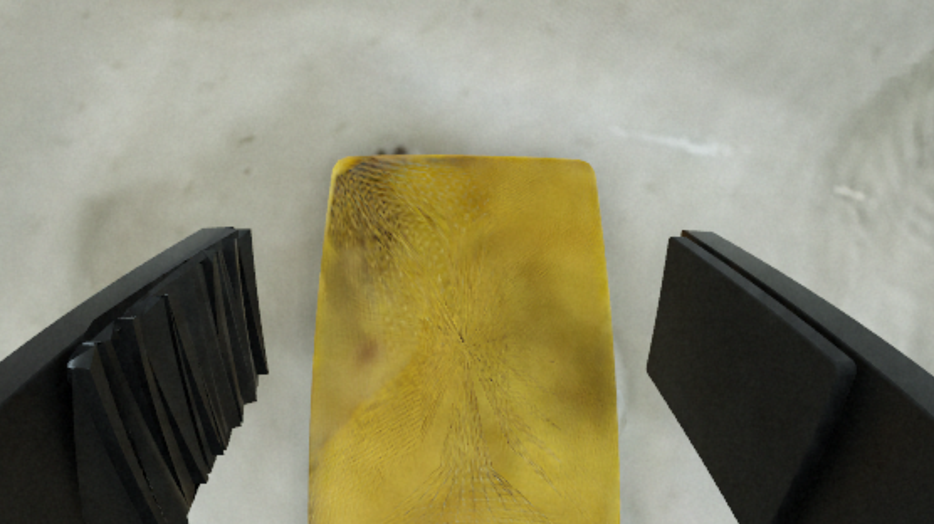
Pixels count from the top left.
Compute the left/right, up/down and forward/back components of the move to point (380, 390), in the hand frame.
=> You'd move 1.8 cm to the left, 2.8 cm down and 1.7 cm forward.
Estimate depth: point (466, 202).
=> Roughly 12.4 cm.
For pointing straight at point (435, 193), is the needed shift up or down in the camera frame?
=> Head up to aim at point (435, 193).
If we only count the gripper's forward direction, how far is point (435, 193) from the fingertips?
=> Roughly 4.9 cm.
To aim straight at point (466, 202), how far up or down in the gripper's frame should the gripper travel?
=> 0.8 cm up relative to the gripper axis.
